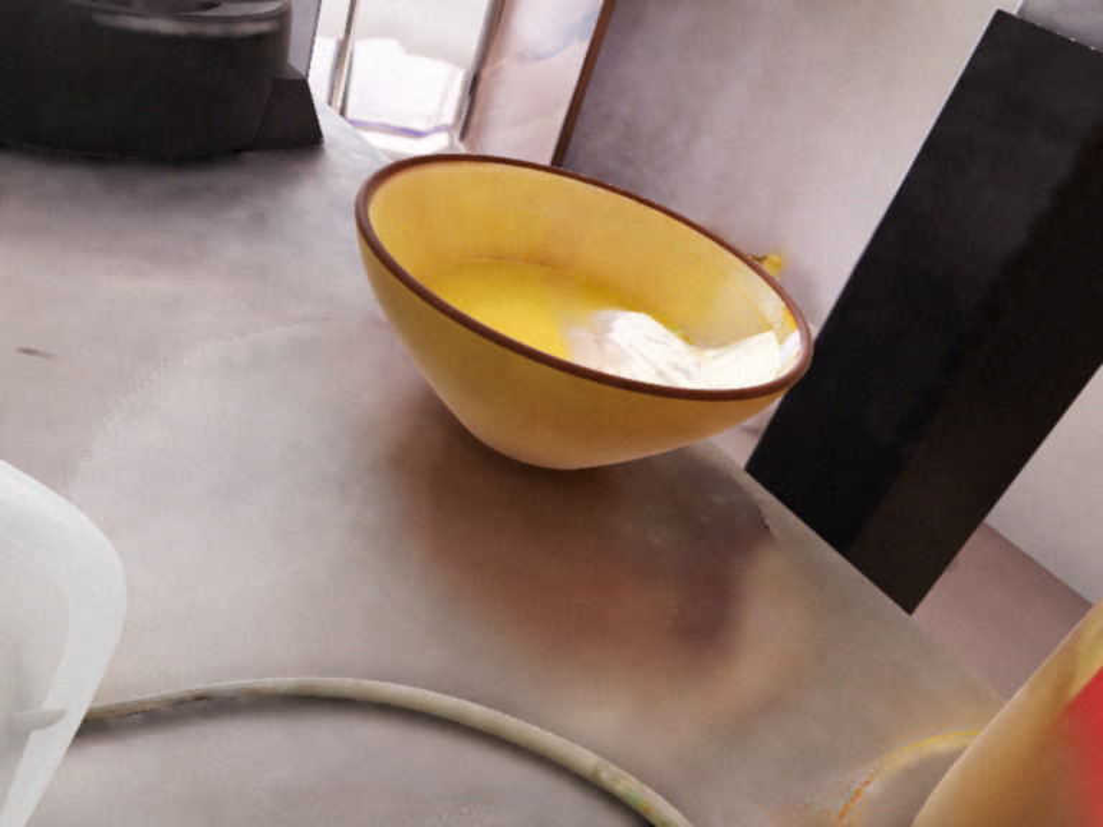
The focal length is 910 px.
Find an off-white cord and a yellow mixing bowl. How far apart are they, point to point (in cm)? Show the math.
Off-white cord: at (642, 797), depth ≈ 25.3 cm
Yellow mixing bowl: at (529, 269), depth ≈ 43.3 cm
Offset in the image plane ≈ 17.9 cm
Depth offset = 43.3 − 25.3 = 18.0 cm
Total distance = √(offset in the image plane² + depth offset²) = √(17.9² + 18.0²) = 25.4 cm
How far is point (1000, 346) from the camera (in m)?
0.599
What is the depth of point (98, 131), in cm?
46.1
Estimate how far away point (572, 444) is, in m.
0.324
